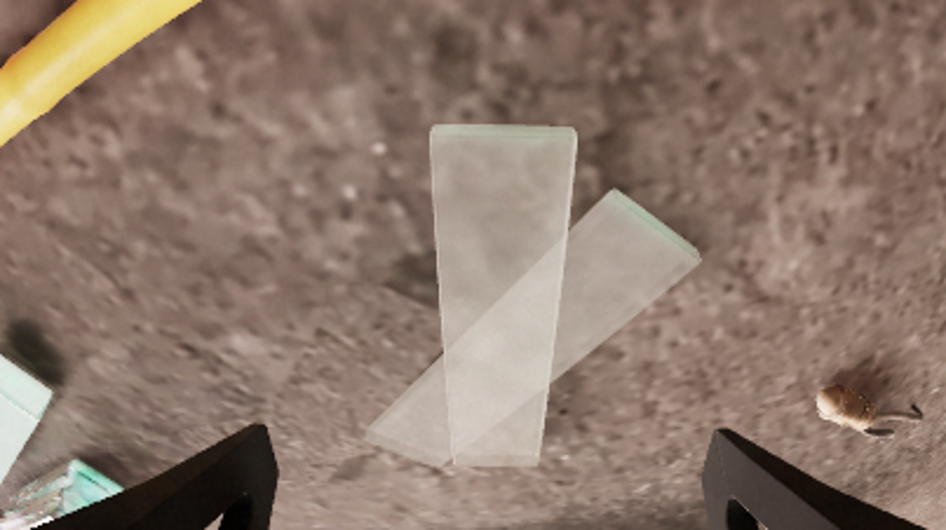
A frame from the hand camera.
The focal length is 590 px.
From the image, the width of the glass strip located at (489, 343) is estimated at 0.03 meters.
